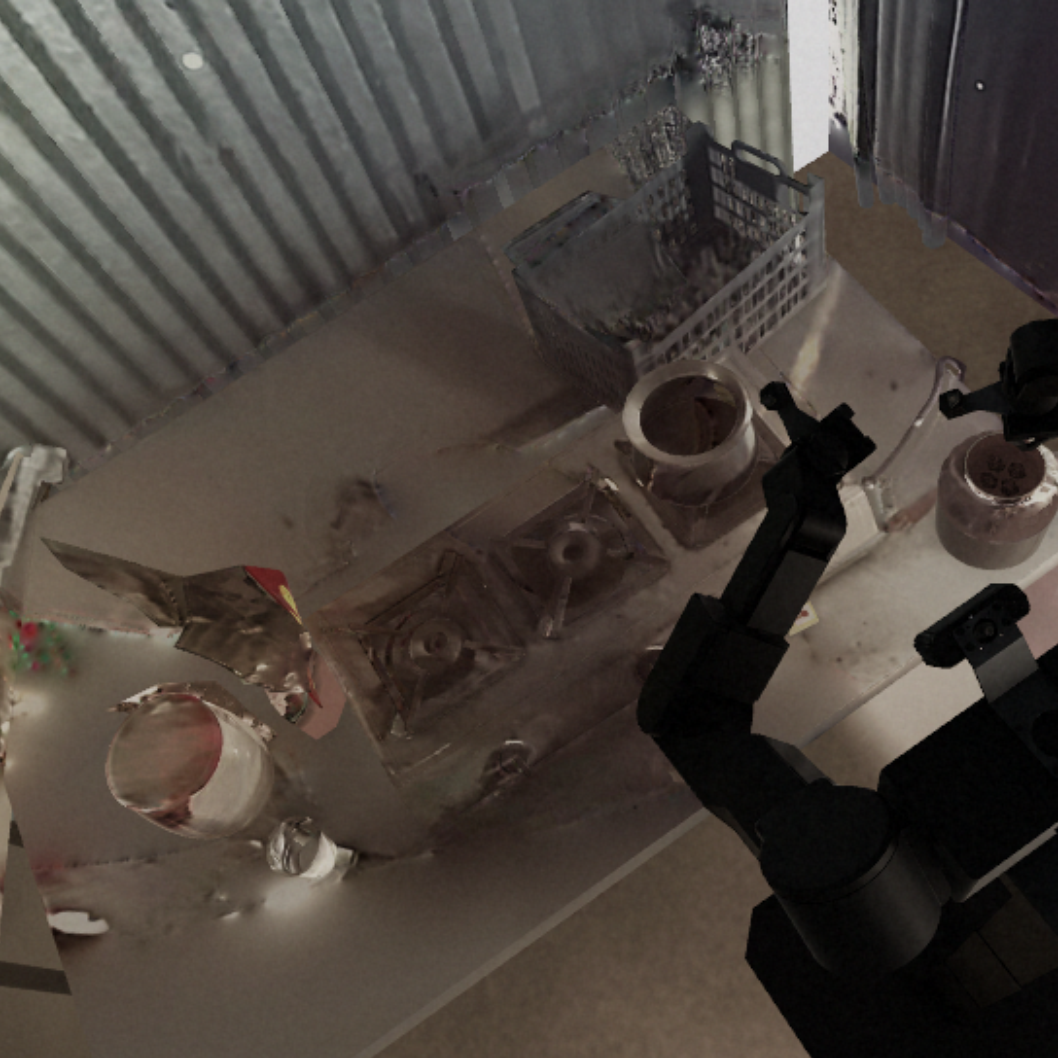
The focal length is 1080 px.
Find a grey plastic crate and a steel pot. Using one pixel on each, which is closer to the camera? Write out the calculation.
Grey plastic crate: pixel (675, 304), depth: about 185.6 cm
Steel pot: pixel (668, 419), depth: about 153.5 cm
Comparison: 153.5 < 185.6
Closer: steel pot
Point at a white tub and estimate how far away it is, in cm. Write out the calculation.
Position in the image: (244, 782)
Edge pixels: (183, 835), (252, 728)
Size in pixels = sqrt((252 - 183)^2 + (835 - 728)^2) = 127 px
Actual size: about 17.1 cm
Depth = focal length * actual size / size in pixels = 1080 * 17.1 / 127 = 145.4 cm
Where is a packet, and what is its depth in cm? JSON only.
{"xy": [240, 621], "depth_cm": 143.9}
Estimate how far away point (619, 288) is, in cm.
174.7
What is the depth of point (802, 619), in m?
1.559
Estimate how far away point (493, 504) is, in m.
1.587
